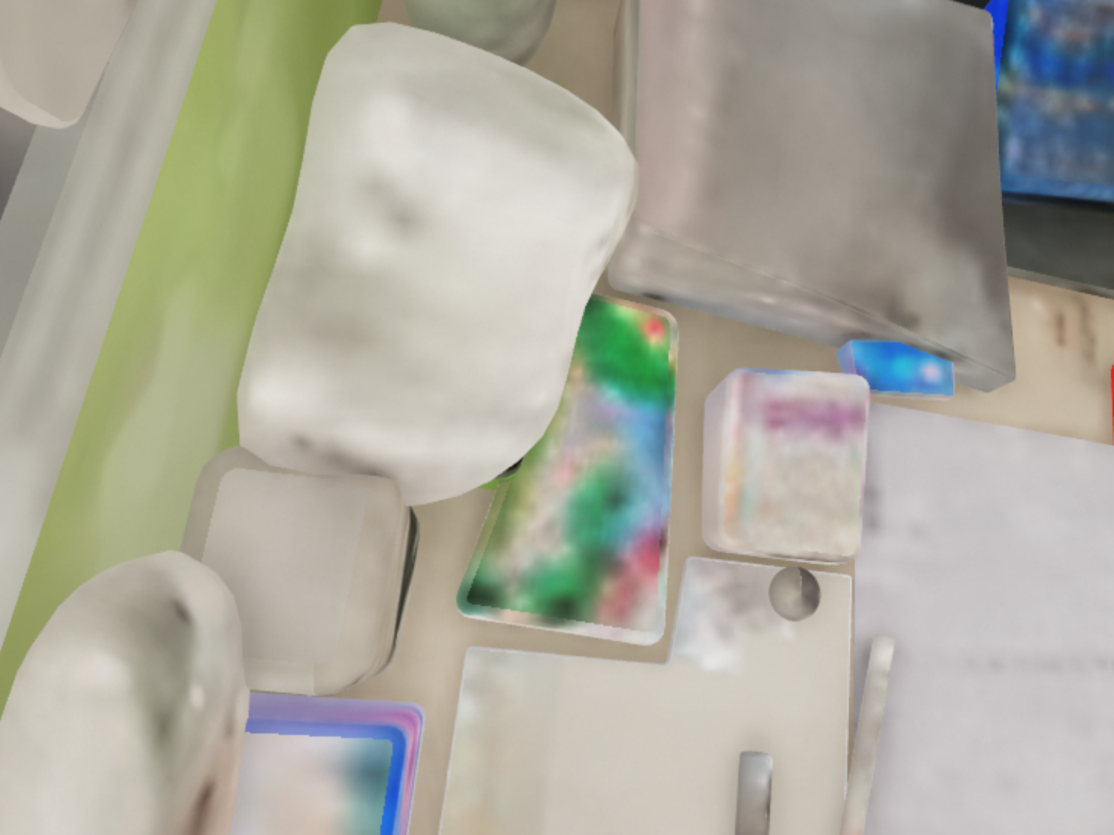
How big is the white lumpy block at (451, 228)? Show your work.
True size ≈ 12.4 cm
Edges: (378, 475), (502, 57)
Size in pixels = √((502 - 378)² + (475 - 57)²) = 436 px
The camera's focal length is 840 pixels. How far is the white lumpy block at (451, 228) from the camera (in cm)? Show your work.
Distance from the camera = focal length × true size / size in pixels = 840 × 12.4 / 436 = 23.9 cm
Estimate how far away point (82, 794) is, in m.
0.137
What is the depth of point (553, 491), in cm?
29.7
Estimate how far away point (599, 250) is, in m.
0.251
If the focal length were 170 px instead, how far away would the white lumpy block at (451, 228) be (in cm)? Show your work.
Distance from the camera = focal length × true size / size in pixels = 170 × 12.4 / 436 = 4.8 cm
